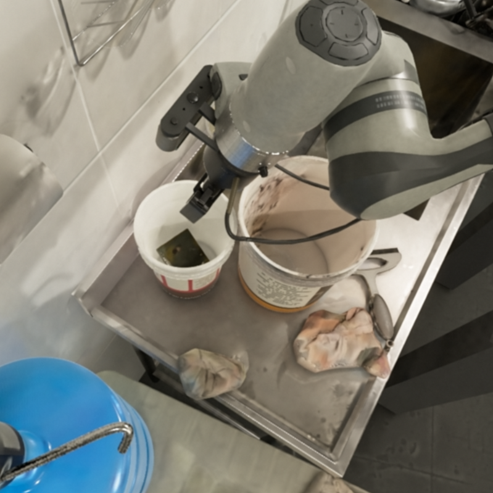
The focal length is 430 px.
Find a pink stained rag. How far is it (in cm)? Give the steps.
Pixel: (331, 334)
Opposite edges: (298, 335), (380, 343)
Size in the image = √((380 - 298)² + (343 - 335)²) = 82 px
Actual size ≈ 16.7 cm
Depth = focal length × actual size / size in the image = 430 × 16.7 / 82 = 87.6 cm
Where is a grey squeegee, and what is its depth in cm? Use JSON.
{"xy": [376, 303], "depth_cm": 86.8}
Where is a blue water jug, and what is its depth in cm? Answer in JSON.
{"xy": [48, 488], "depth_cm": 51.4}
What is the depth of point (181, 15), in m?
0.632
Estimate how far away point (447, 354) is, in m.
1.155
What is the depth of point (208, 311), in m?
0.882
